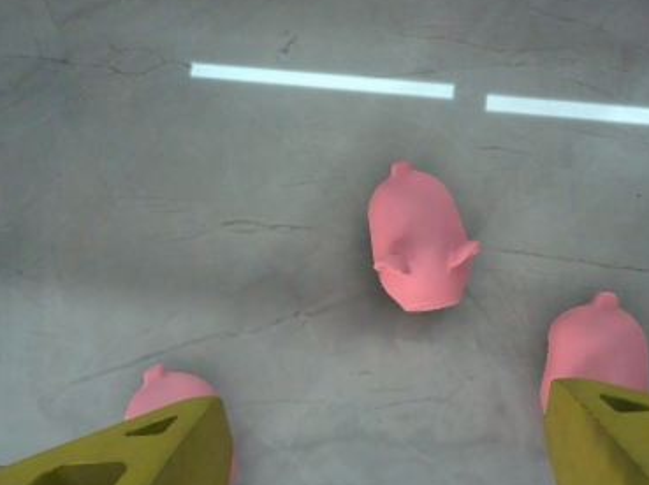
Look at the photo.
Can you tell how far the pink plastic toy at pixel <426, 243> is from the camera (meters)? Looks like 0.169 m.
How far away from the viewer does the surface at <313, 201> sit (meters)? Estimated at 0.207 m.
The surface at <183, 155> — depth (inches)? It's about 8.6 in away.
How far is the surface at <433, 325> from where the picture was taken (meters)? Looks like 0.190 m.
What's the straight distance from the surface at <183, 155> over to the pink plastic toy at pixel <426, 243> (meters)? About 0.102 m apart.
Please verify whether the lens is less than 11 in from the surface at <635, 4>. yes
